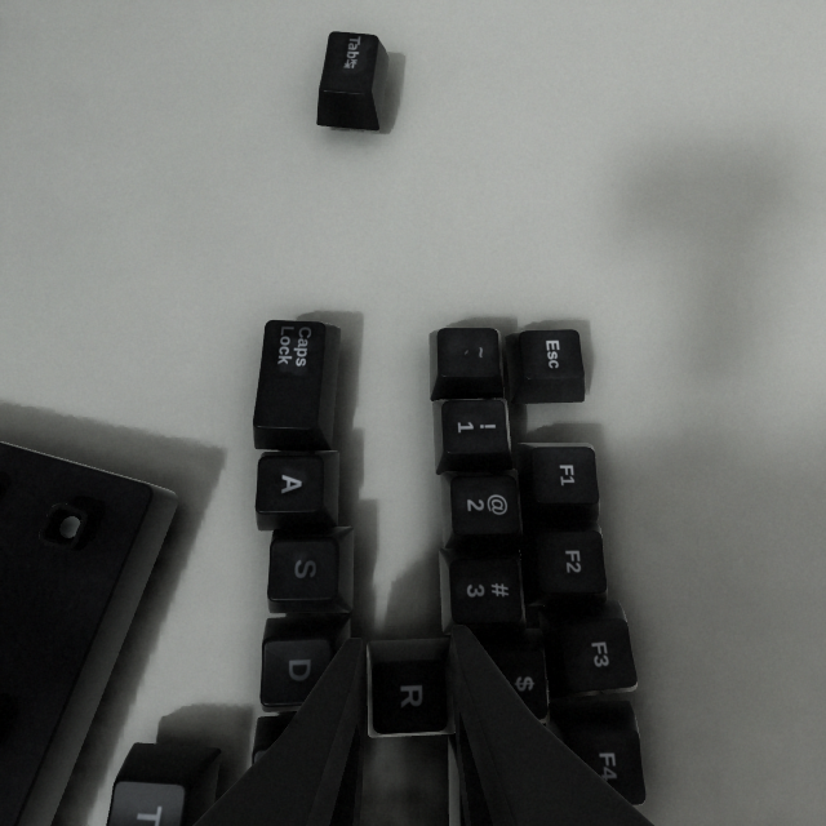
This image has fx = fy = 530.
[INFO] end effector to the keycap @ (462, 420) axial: 2.8 centimeters
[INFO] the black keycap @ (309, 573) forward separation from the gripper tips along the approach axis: 0.9 centimeters
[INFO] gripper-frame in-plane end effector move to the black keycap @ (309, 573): 2.0 centimeters left; 1.4 centimeters up
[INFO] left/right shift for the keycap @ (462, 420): 1.3 centimeters right
